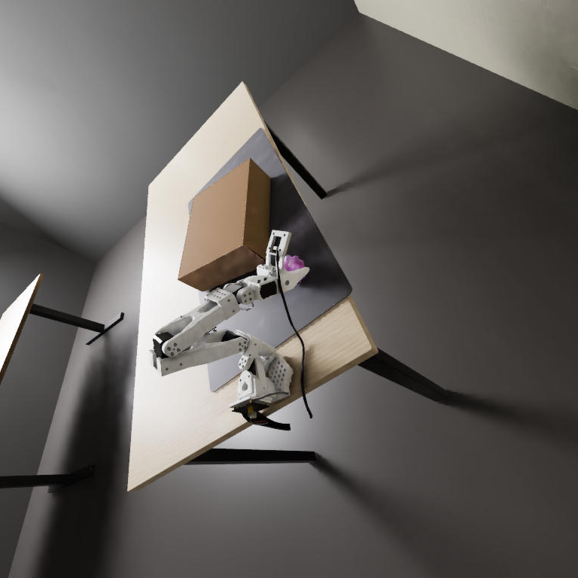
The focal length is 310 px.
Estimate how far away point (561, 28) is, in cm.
102.0
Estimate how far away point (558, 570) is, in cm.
77.3
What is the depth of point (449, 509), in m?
0.945
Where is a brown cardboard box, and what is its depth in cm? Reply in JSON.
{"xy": [232, 221], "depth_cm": 76.1}
